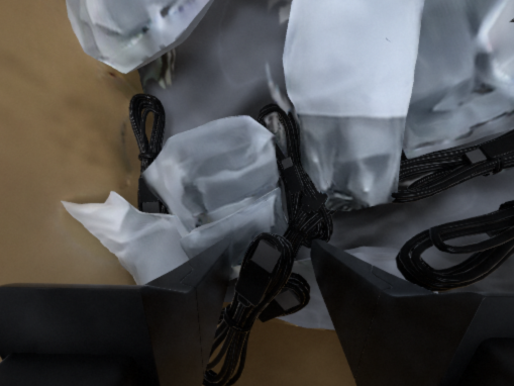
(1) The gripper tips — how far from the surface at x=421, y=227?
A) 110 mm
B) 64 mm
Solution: A)
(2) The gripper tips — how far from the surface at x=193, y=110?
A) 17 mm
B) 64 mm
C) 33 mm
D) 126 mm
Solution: D)
